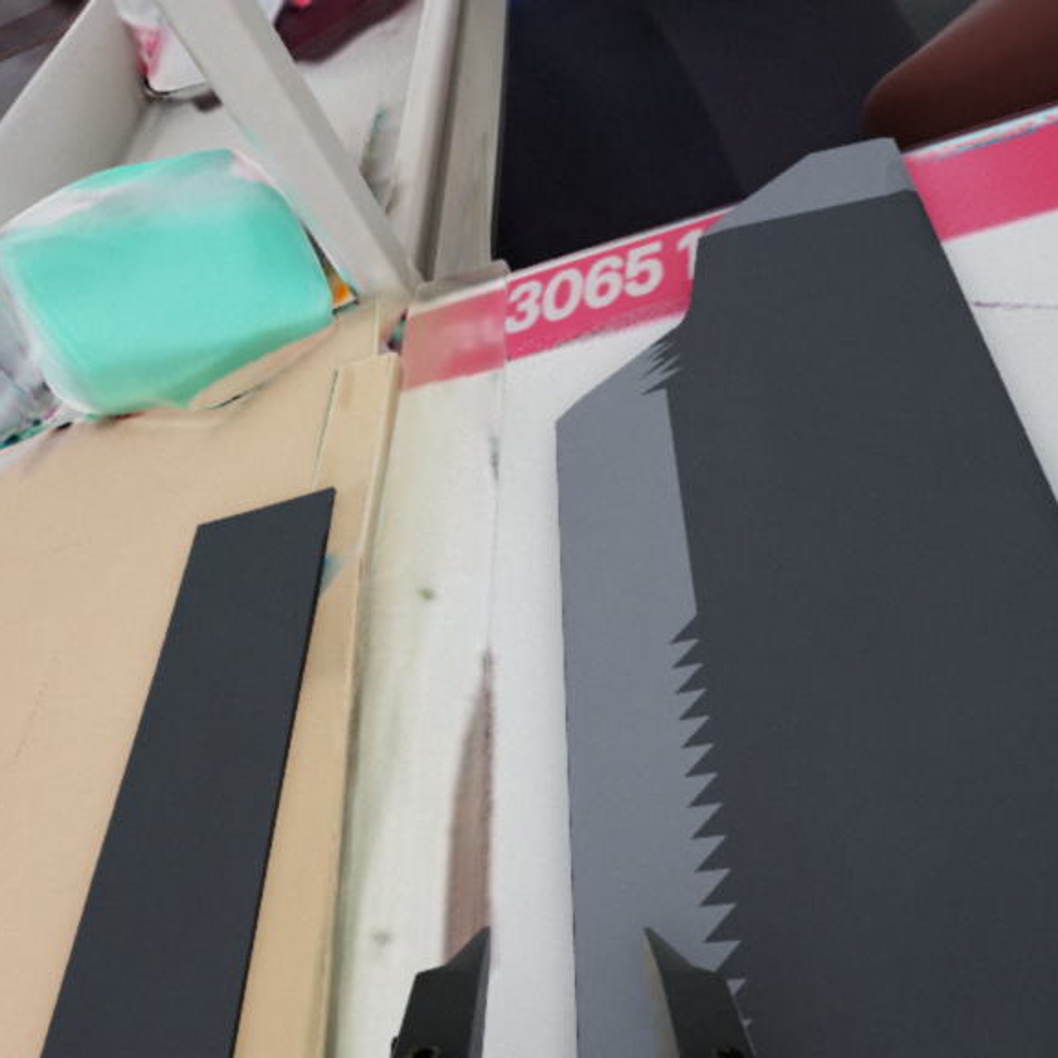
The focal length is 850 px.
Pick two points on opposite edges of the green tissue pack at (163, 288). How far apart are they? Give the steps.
Physical size: about 15.1 cm
Edges: (95, 174), (229, 398)
Size in pixels = sqrt((229 - 95)^2 + (398 - 174)^2) = 261 px
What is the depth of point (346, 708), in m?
0.328
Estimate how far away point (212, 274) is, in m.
0.453
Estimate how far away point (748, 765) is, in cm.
25.6
